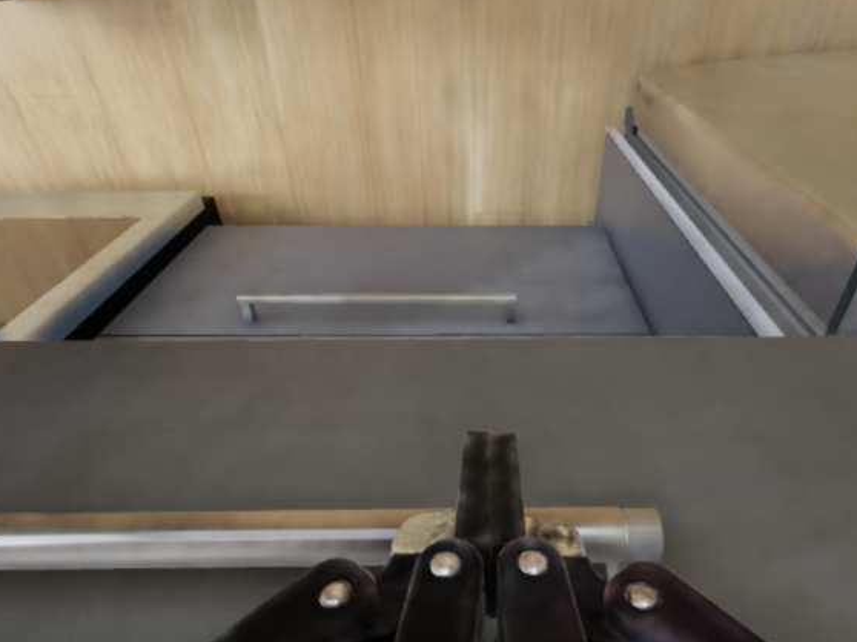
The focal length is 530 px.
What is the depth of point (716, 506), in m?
0.173
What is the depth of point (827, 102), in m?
0.559
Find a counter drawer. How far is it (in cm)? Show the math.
Location: (361, 274)
Edges: (153, 281), (626, 281)
Size in the image = 626 − 153 = 473 px
Physical size ≈ 66.3 cm
Depth = focal length × physical size ÷ size in the image = 530 × 66.3 ÷ 473 = 74.3 cm
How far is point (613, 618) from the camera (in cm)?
8.4
